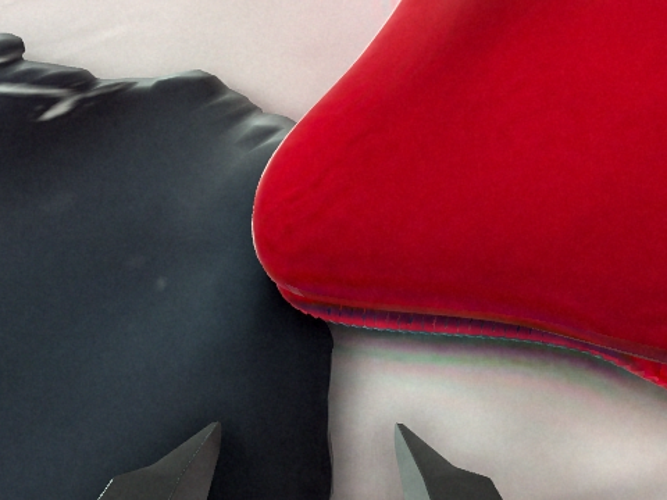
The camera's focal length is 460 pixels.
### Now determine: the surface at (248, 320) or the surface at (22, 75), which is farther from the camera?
the surface at (22, 75)

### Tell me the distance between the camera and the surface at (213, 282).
approximately 5.7 in

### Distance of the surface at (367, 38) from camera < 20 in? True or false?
true

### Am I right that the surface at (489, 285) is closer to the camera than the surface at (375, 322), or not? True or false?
true

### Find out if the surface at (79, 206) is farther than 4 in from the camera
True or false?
true

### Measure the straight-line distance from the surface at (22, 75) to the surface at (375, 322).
approximately 7.2 in

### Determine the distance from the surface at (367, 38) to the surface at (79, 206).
approximately 6.3 in

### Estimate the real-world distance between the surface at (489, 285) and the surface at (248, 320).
approximately 2.7 in

